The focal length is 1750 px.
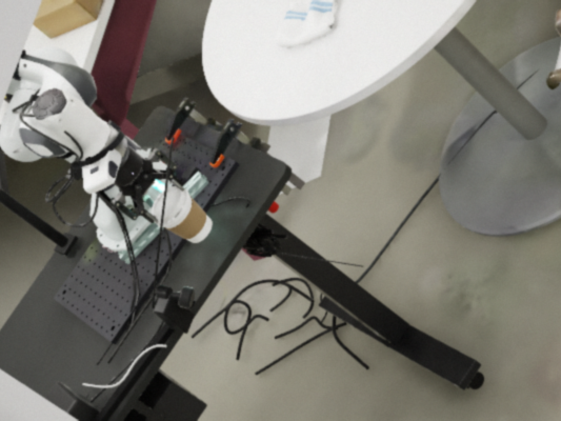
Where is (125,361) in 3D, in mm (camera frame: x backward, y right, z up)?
(-3568, -316, -308)

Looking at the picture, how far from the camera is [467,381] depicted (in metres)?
3.95

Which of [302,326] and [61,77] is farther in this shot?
[302,326]

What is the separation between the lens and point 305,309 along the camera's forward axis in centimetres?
458.0

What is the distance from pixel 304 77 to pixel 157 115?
0.41 metres

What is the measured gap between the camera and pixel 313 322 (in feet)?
14.87

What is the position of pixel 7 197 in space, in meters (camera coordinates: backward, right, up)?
(-3.825, -0.596, 0.029)

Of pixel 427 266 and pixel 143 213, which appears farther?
pixel 427 266

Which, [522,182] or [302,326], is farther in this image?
[302,326]

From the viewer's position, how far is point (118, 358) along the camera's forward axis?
3592 mm

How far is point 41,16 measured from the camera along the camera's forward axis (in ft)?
15.11

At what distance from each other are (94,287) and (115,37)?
3.419ft

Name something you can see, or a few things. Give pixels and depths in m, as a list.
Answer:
- paper cup (196, 226): 3.419 m

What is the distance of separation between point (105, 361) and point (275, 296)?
113.8 centimetres

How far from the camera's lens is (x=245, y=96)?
3.89 m

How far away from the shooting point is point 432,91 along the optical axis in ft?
15.55

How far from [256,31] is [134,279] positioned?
71.6cm

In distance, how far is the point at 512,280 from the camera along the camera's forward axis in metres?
4.13
